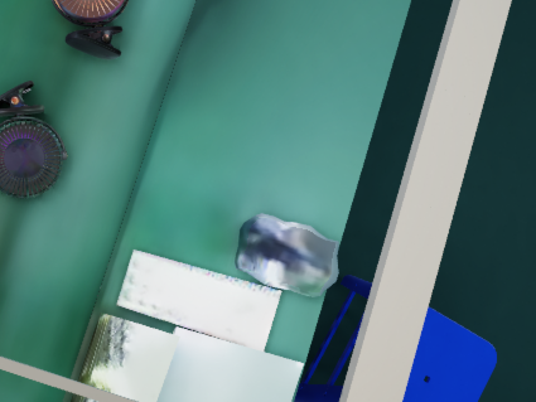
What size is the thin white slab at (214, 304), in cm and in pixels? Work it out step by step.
True span: about 29.2 cm
Endpoints: (125, 279), (272, 321)
Apparent span = sqrt((272 - 125)^2 + (321 - 279)^2) = 153 px
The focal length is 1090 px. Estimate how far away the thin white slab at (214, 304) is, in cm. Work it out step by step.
Depth = focal length * true span / apparent span = 1090 * 29.2 / 153 = 208.0 cm
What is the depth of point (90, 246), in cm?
208.6
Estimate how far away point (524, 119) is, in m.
2.979
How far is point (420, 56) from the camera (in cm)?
298.1
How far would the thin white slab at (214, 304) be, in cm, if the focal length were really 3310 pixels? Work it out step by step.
Depth = focal length * true span / apparent span = 3310 * 29.2 / 153 = 631.7 cm
